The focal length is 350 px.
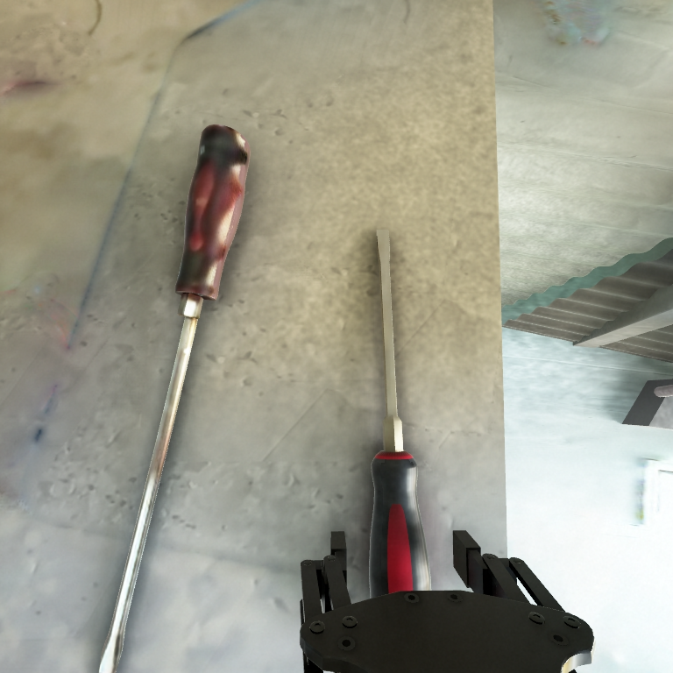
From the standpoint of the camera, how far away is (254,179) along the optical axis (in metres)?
0.24

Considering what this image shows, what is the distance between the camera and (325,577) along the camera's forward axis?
0.460ft

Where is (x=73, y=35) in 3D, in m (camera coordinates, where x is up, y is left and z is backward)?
(0.218, 0.191, -0.251)

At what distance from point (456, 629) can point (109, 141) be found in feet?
1.06

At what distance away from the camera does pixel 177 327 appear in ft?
0.71

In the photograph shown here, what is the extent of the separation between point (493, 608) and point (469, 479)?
3.69 inches

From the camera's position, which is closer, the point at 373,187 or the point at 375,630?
the point at 375,630

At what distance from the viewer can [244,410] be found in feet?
0.68

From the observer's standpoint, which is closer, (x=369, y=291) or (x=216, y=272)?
(x=216, y=272)

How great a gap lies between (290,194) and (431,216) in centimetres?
9.7

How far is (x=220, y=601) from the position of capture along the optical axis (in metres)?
0.19

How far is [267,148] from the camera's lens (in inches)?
9.46

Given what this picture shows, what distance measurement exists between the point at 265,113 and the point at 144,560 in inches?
11.50

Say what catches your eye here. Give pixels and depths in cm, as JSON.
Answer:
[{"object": "long screwdriver", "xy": [202, 219], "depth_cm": 19.6}]

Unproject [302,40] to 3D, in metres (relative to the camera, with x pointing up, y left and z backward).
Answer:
(0.221, 0.025, -0.258)

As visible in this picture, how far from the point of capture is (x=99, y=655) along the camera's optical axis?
182 millimetres

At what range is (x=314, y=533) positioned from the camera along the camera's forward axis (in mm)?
197

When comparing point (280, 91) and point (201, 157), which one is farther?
point (280, 91)
